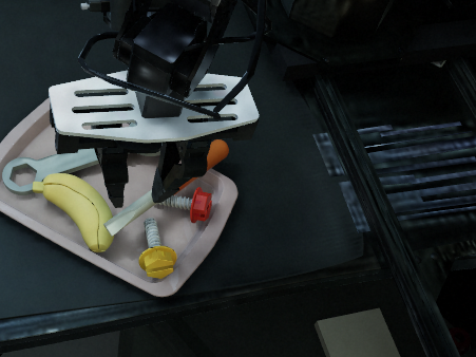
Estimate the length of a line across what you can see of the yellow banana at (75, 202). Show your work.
Actual span ≈ 8.4 cm
Endpoints: (48, 174), (112, 239)
Apparent span = √((112 − 48)² + (239 − 174)²) = 91 px
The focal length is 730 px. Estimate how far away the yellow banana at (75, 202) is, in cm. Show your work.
Depth = focal length × actual span / apparent span = 730 × 8.4 / 91 = 67.4 cm
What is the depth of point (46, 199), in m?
0.664
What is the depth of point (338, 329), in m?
0.822
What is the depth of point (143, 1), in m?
0.455
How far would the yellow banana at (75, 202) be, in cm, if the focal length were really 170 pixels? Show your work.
Depth = focal length × actual span / apparent span = 170 × 8.4 / 91 = 15.7 cm
